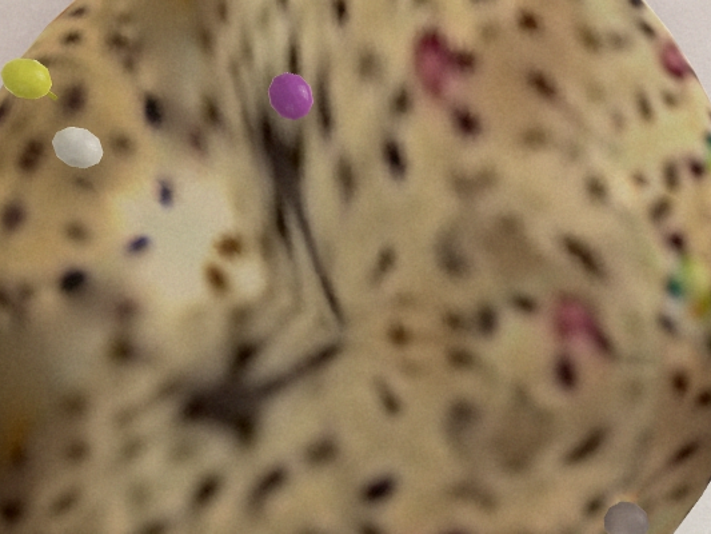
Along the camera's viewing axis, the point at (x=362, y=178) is 0.087 m out.
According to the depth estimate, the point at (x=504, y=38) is 0.088 m from the camera.
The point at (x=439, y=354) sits 0.085 m from the camera.
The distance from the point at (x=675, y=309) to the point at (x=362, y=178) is 0.030 m.
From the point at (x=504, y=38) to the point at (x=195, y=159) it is 0.030 m.
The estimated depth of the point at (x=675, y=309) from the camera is 0.087 m.
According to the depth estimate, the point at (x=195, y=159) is 0.086 m from the camera.
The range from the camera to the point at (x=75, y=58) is 0.089 m.
